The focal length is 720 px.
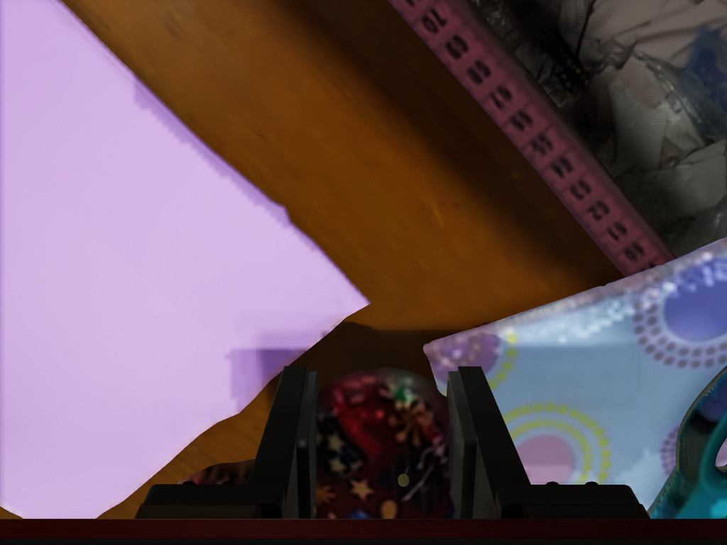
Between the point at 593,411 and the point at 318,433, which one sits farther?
the point at 593,411

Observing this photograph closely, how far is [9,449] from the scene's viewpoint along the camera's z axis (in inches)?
10.80

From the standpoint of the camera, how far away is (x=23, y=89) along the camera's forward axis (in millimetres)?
209

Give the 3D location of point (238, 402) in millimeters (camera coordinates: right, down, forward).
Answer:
(-45, 47, 262)

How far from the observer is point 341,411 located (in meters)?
0.194

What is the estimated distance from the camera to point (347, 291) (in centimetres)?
24.0

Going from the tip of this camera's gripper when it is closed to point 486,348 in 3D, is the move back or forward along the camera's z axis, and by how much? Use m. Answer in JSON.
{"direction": "forward", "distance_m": 0.026}

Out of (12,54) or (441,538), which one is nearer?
(441,538)

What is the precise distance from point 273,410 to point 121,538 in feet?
0.198

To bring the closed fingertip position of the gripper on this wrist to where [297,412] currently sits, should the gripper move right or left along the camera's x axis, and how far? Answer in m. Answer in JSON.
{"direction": "left", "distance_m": 0.022}

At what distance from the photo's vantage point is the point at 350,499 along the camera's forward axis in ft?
0.647

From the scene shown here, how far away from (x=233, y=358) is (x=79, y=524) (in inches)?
4.90

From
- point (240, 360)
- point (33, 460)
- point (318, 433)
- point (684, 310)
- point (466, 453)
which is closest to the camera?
point (466, 453)

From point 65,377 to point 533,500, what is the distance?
182 mm

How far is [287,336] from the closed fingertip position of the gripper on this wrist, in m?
0.054

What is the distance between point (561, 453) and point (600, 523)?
0.130 meters

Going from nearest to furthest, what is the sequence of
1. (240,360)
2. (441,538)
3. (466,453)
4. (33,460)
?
(441,538), (466,453), (240,360), (33,460)

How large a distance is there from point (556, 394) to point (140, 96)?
16.2cm

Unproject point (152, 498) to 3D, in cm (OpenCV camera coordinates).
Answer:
(-4.1, 4.4, 14.1)

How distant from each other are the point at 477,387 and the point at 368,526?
7.2 cm

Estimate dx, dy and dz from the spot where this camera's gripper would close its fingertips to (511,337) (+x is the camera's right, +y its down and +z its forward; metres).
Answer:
(0.042, -0.019, 0.025)

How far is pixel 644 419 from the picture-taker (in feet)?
0.816

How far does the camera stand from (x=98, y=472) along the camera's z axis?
0.280m

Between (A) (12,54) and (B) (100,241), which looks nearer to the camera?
(A) (12,54)

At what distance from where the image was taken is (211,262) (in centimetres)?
23.5

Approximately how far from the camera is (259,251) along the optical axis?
233 mm

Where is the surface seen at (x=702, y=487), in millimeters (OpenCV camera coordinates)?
(113, 72, 242)
